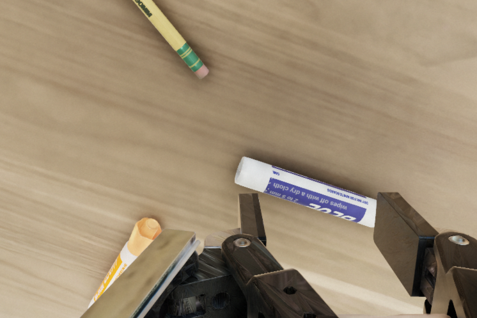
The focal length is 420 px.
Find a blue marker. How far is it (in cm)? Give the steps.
Position in the image: (356, 210)
Endpoints: (303, 205), (311, 178)
Size in pixels = √((311 − 303)² + (205 − 178)²) = 28 px
True size ≈ 1.7 cm
Distance = focal length × true size / size in pixels = 420 × 1.7 / 28 = 25.5 cm
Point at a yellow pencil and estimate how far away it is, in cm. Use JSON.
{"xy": [180, 47], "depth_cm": 21.2}
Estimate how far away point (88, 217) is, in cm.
30.2
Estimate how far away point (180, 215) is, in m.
0.292
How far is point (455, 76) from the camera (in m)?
0.215
